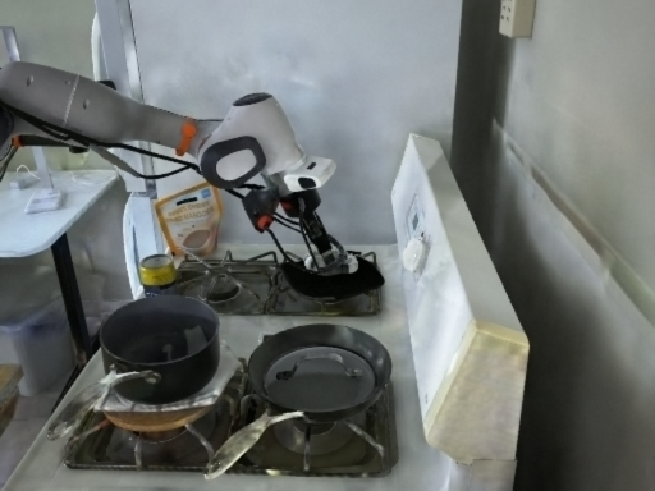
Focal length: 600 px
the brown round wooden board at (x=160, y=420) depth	81.1 cm
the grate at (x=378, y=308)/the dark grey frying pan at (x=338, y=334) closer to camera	the dark grey frying pan
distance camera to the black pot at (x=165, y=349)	93.7 cm
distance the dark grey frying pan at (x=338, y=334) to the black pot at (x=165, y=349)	27.1 cm
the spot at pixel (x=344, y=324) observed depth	110.6 cm
